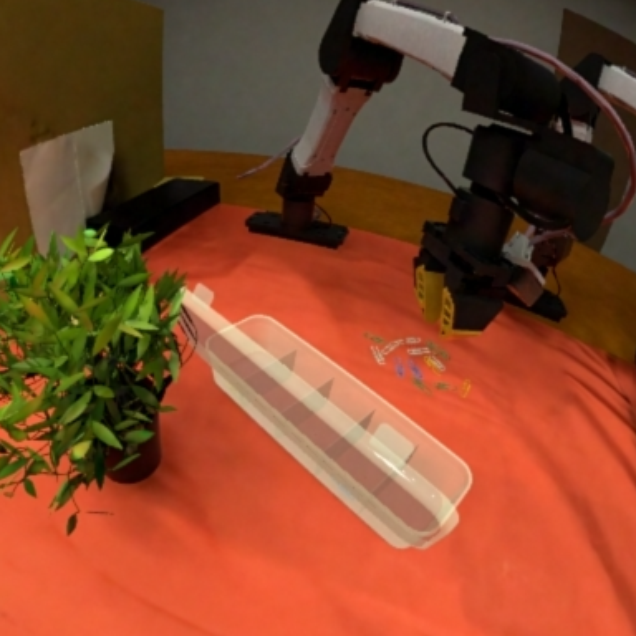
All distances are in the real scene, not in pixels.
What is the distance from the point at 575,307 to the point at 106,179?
103.0cm

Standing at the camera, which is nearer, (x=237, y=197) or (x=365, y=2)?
(x=365, y=2)

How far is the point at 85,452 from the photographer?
0.150 meters

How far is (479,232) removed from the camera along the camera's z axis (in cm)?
29.8

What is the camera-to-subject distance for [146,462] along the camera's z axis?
0.913 feet

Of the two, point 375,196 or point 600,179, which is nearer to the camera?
point 600,179

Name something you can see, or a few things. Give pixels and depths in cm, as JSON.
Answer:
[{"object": "clear compartment box", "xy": [312, 393], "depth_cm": 22.0}, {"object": "green plant", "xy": [95, 416], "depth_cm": 16.3}]

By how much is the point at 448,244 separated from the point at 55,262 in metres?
0.325

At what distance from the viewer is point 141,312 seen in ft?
0.629

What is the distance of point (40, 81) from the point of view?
1.212 ft

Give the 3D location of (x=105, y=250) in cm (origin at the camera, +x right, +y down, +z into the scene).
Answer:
(-12.4, -4.4, 19.7)

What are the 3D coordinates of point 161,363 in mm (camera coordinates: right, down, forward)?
(-91, 25, 204)

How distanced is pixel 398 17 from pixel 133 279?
14.63 inches

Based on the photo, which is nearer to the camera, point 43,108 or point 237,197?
point 43,108

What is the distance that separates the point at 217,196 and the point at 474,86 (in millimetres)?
680

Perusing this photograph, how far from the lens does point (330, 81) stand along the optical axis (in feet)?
1.472

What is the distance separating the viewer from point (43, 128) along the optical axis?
0.411 m

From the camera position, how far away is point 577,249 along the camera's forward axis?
108.3 cm
